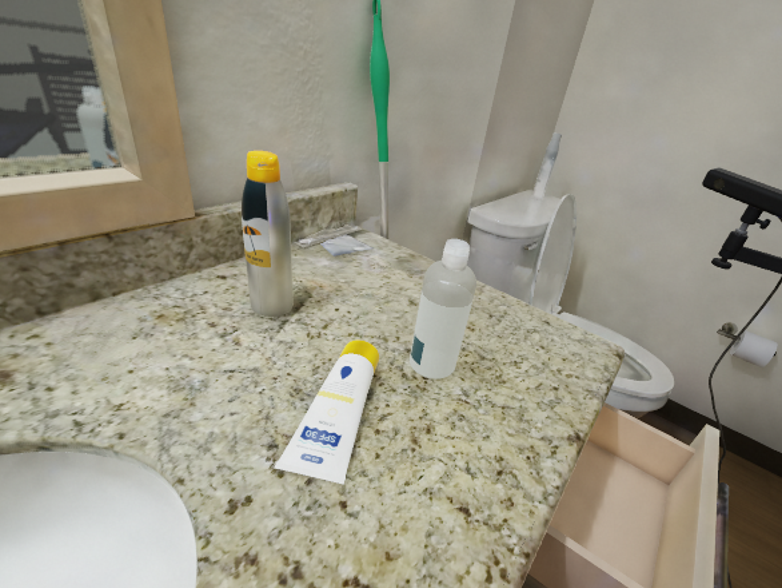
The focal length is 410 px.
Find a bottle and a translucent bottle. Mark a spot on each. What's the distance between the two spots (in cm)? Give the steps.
Bottle: pixel (270, 199), depth ≈ 44.4 cm
Translucent bottle: pixel (441, 293), depth ≈ 41.5 cm
Offset across the image ≈ 21.3 cm
Depth offset = 44.4 - 41.5 = 2.9 cm
Distance = √(offset across the image² + depth offset²) = √(21.3² + 2.9²) = 21.5 cm
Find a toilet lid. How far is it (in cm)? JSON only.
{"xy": [543, 289], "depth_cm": 135.5}
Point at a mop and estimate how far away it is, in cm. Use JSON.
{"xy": [379, 88], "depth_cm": 68.5}
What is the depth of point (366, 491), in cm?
34.8
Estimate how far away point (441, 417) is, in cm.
43.3
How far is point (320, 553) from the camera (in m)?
0.300
